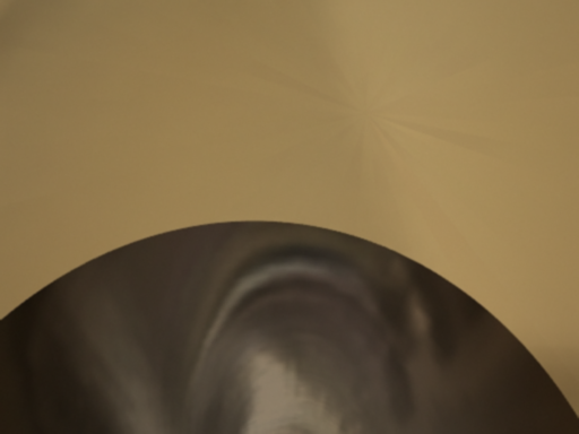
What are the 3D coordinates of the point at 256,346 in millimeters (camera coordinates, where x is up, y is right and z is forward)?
(-21, -5, 97)

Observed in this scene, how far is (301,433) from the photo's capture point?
0.147m

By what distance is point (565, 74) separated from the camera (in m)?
0.022

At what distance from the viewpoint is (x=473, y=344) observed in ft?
0.212

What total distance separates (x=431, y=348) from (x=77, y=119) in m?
0.064

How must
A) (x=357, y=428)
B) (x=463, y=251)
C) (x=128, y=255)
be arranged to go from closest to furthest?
(x=463, y=251) < (x=128, y=255) < (x=357, y=428)

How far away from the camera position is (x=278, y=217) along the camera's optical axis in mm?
18

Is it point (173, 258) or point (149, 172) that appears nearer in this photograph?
point (149, 172)

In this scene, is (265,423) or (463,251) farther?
(265,423)

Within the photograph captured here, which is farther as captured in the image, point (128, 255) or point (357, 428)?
point (357, 428)

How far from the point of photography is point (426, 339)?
7.5cm

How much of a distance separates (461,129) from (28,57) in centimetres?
1.5

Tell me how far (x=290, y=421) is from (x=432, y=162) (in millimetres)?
129

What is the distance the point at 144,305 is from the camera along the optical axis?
0.210ft

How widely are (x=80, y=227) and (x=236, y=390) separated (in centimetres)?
9.8

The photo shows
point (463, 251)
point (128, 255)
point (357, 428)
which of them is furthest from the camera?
point (357, 428)

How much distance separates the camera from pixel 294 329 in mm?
93

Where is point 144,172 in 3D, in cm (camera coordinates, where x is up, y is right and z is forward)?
(0.1, -0.5, 1.9)

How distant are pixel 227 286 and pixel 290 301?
0.039 feet

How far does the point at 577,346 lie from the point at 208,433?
0.350 ft

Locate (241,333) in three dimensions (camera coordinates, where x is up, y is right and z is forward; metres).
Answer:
(-0.018, -0.007, 0.090)

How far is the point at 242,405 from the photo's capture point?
118mm

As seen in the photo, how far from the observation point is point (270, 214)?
0.018 meters
